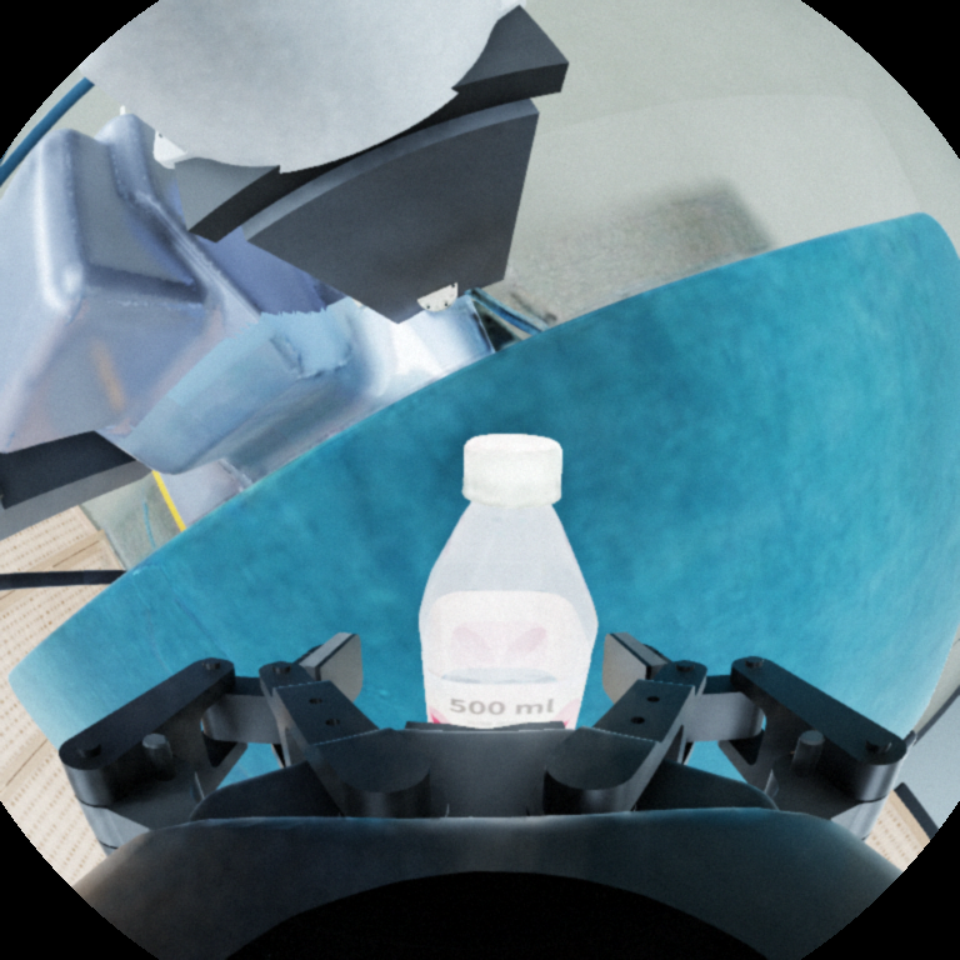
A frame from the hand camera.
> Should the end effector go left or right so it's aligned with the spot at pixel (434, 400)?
left
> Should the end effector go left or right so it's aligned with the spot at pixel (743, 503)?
right
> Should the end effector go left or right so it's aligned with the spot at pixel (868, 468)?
right
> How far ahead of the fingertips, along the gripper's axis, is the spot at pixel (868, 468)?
1.4 cm
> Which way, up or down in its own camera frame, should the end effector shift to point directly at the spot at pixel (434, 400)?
up
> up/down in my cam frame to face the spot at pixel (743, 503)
up
